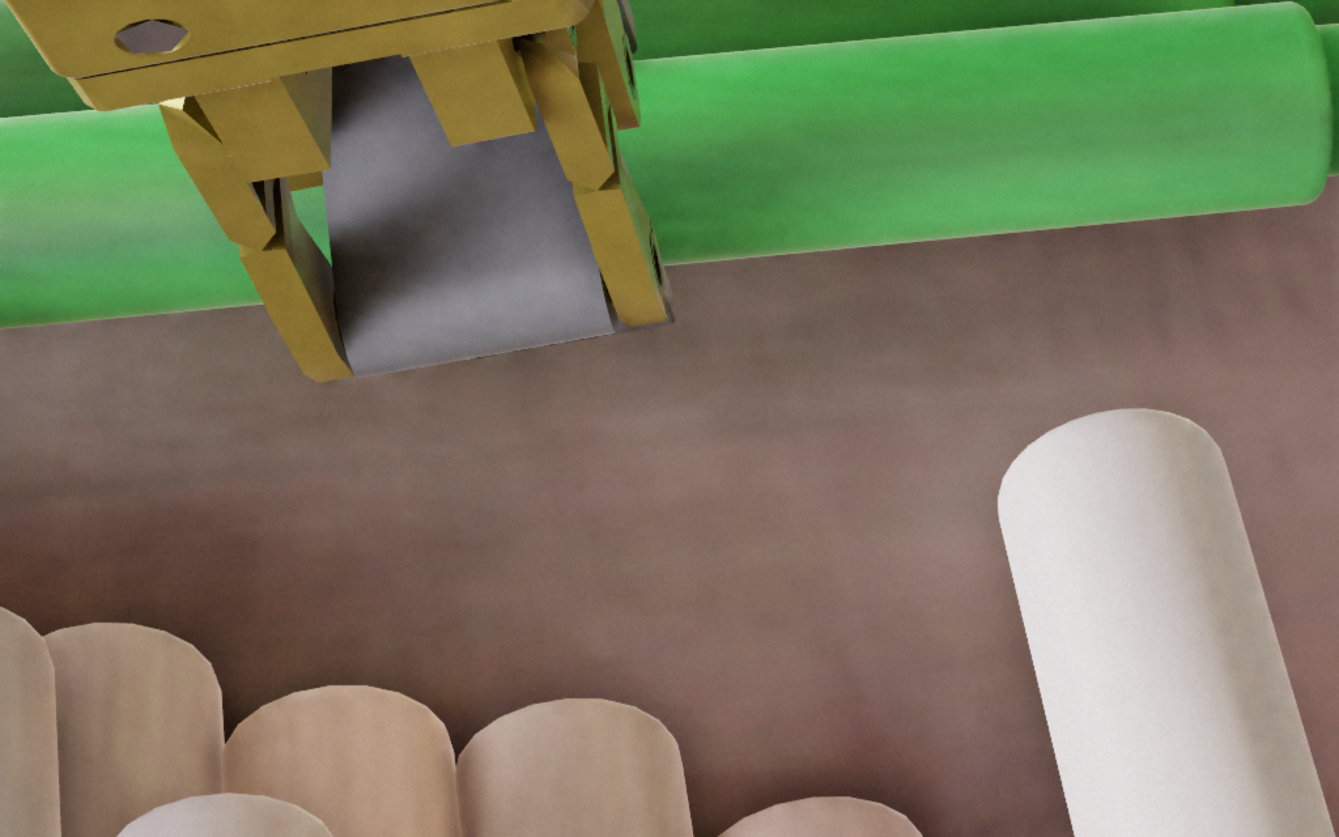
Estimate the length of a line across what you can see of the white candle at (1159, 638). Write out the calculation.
Physical size ≈ 2.3 cm
Edges: (1035, 669), (1269, 611)
Size in the image = √((1269 - 1035)² + (669 - 611)²) = 241 px
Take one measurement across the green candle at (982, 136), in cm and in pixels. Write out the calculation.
Physical size ≈ 2.2 cm
Edges: (973, 30), (992, 233)
Size in the image = √((992 - 973)² + (233 - 30)²) = 204 px
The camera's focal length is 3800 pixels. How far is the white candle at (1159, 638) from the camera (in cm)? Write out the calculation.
Distance from the camera = focal length · physical size / size in the image = 3800 · 2.3 / 241 = 36.3 cm
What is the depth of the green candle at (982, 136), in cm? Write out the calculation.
Distance from the camera = focal length · physical size / size in the image = 3800 · 2.2 / 204 = 41.0 cm
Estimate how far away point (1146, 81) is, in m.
0.408
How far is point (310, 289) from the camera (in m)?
0.329
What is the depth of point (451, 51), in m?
0.288
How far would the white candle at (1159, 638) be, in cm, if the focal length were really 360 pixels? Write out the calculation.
Distance from the camera = focal length · physical size / size in the image = 360 · 2.3 / 241 = 3.4 cm
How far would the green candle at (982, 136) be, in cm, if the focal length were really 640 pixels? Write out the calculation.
Distance from the camera = focal length · physical size / size in the image = 640 · 2.2 / 204 = 6.9 cm
